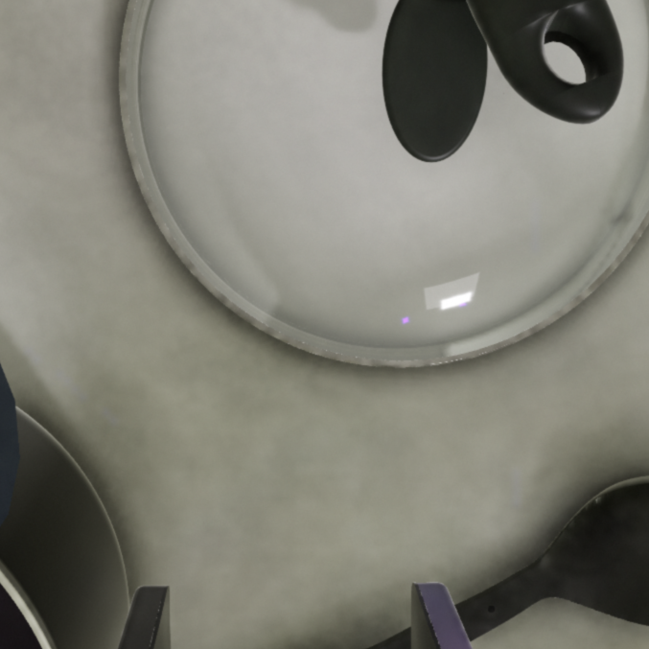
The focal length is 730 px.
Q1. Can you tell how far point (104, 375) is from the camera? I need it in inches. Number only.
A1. 12.5

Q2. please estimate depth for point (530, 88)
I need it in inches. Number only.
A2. 8.2

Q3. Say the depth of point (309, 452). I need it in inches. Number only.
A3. 13.2

